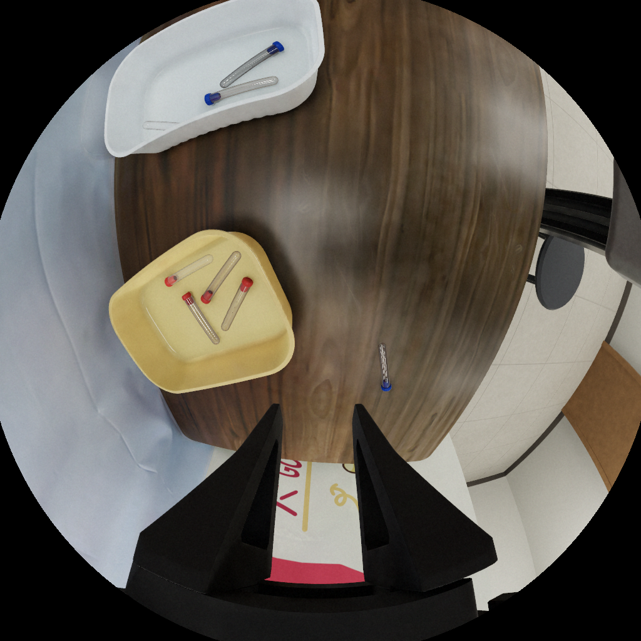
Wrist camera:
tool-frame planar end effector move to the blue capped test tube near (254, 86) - 6.6 centimetres to the left; 21.9 centimetres up
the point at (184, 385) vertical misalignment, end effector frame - 13.3 centimetres down
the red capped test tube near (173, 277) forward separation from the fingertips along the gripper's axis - 17.7 centimetres
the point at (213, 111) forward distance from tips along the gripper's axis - 12.6 centimetres
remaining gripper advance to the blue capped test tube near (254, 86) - 18.0 centimetres
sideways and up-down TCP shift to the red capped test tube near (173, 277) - 18.4 centimetres to the left; 0.6 centimetres up
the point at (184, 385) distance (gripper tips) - 26.4 centimetres
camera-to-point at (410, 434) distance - 39.3 centimetres
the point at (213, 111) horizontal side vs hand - Left
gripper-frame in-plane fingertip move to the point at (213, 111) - 8.6 centimetres to the left; 17.2 centimetres up
